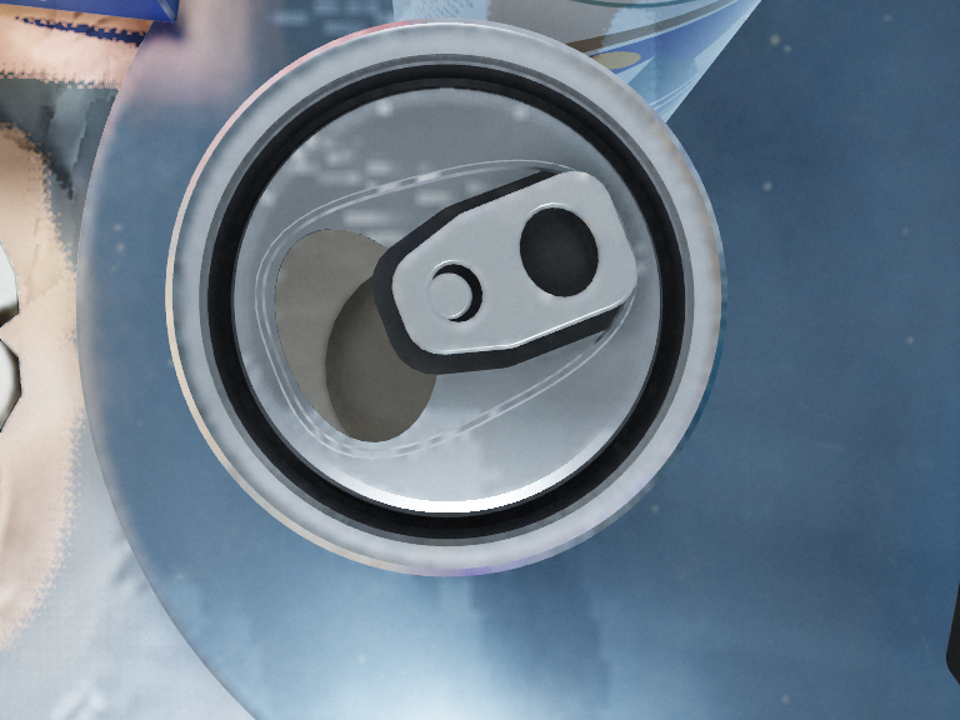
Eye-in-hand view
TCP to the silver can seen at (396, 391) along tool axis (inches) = 5.4
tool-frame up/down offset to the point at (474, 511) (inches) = 0.4 down
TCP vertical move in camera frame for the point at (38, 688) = down
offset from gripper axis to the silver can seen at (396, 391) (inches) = 0.5 left, then 1.6 down
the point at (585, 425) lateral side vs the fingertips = right
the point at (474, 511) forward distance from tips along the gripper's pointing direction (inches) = 0.9
